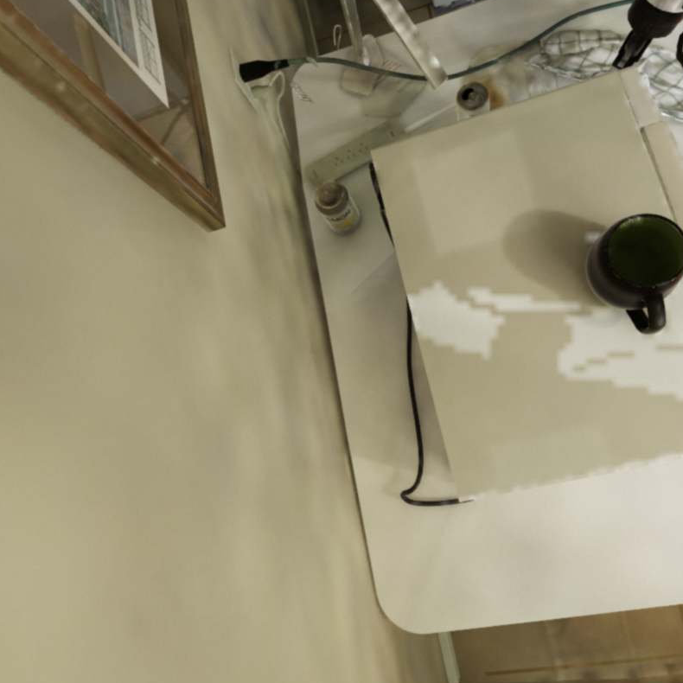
Depth reading at the black mug at column 625, row 264 (inches)? Tell me briefly. 28.8 inches from the camera.
Nearer to camera: the cable at column 545, row 33, or the white microwave at column 462, row 189? Tell me briefly. the white microwave
Please report the distance between the lens and point column 377, row 55. Use inches. Tell me briefly. It's roughly 47.9 inches from the lens.
